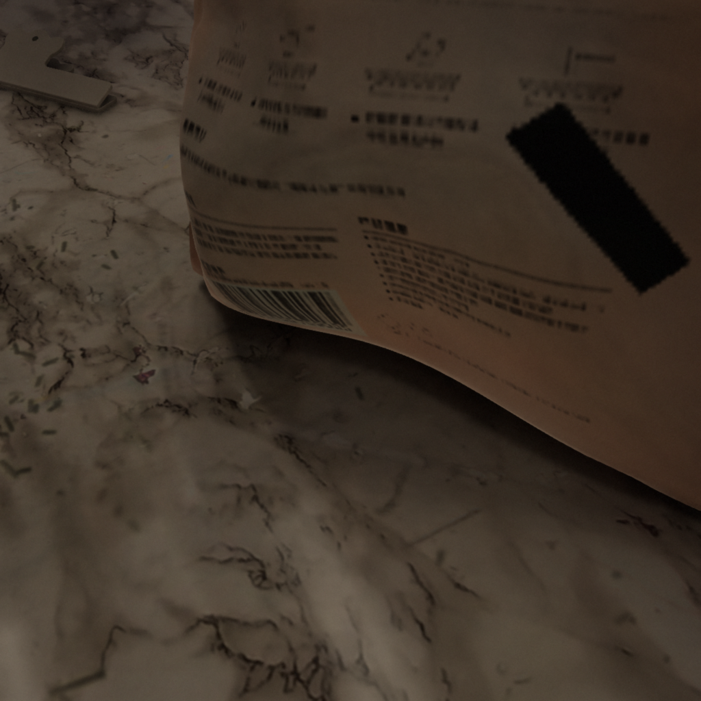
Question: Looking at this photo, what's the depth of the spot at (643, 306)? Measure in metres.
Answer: 0.272

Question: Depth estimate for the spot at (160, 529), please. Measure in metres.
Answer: 0.327

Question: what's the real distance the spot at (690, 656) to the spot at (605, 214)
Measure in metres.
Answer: 0.138

